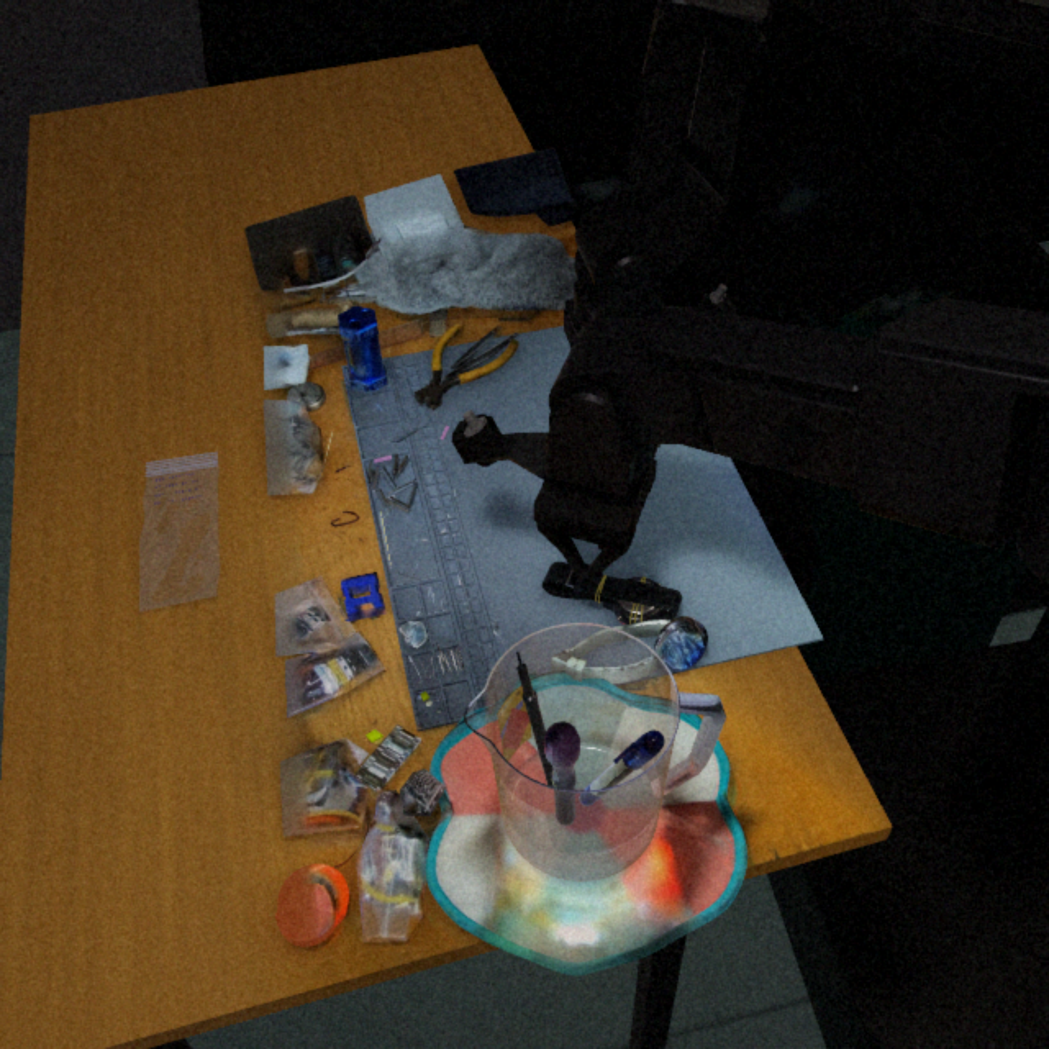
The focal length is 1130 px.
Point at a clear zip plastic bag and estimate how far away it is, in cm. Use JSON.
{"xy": [190, 535], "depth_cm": 97.8}
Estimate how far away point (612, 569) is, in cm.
95.0
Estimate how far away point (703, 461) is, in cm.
103.1
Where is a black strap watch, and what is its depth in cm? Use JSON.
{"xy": [656, 605], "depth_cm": 89.5}
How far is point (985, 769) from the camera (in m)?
1.602
